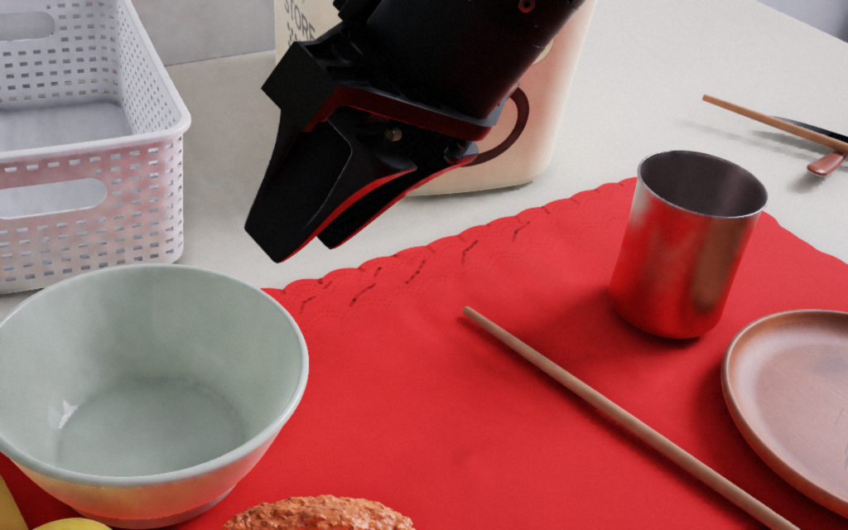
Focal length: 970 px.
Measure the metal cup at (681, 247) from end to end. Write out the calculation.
Physical size: about 10.1 cm
Endpoints: (653, 333), (712, 154)
Size in the image = sqrt((712 - 653)^2 + (333 - 154)^2) = 188 px
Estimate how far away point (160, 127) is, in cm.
54.1
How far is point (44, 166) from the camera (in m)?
0.459
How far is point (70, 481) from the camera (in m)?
0.330
